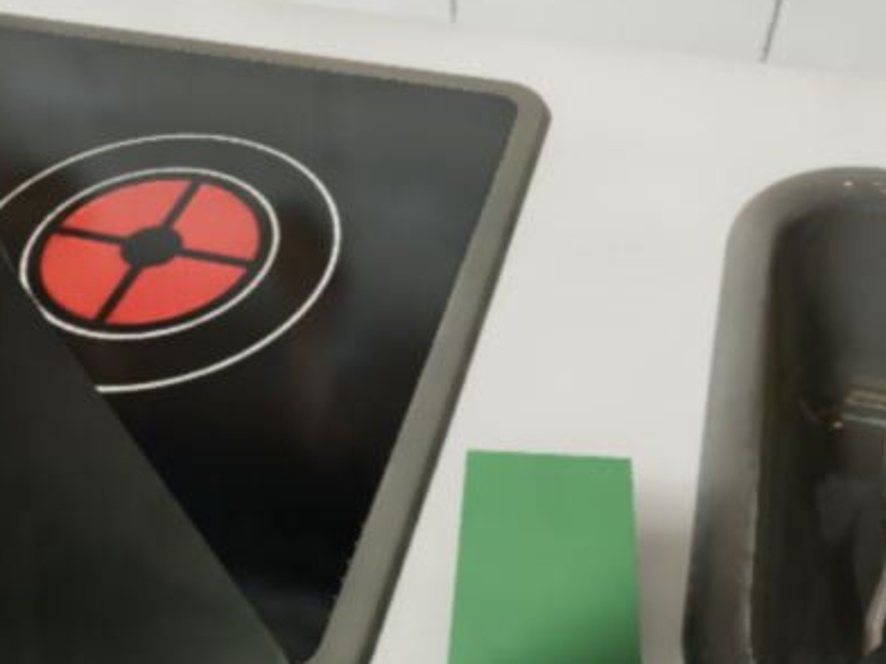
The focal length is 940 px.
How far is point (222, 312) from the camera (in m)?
0.21
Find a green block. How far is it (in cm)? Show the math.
Location: (532, 644)
Endpoints: (452, 612), (639, 622)
Apparent span = sqrt((639 - 452)**2 + (622 - 612)**2) = 187 px
True span ~ 2.6 cm
Depth = focal length * true span / apparent span = 940 * 2.6 / 187 = 13.1 cm
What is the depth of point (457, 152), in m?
0.26
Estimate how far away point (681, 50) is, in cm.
29.4
